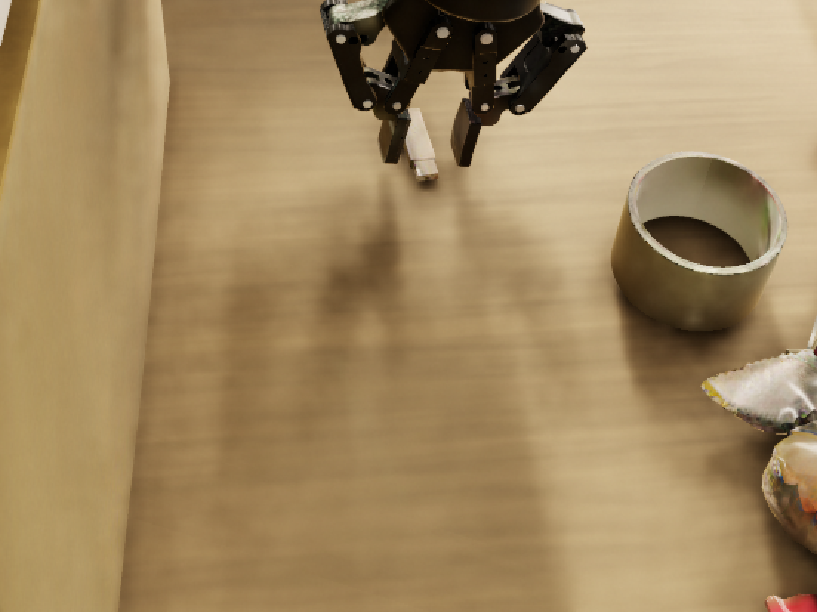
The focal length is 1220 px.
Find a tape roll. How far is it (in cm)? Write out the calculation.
Pixel: (742, 206)
Edges: (670, 324), (726, 158)
Size in pixels = √((726 − 670)² + (324 − 158)²) = 175 px
Physical size ≈ 9.7 cm
Distance = focal length × physical size ÷ size in pixels = 1220 × 9.7 ÷ 175 = 67.6 cm
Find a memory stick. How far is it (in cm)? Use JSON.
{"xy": [425, 163], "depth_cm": 68.8}
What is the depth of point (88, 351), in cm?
43.6
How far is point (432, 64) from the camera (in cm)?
61.8
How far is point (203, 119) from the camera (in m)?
0.69
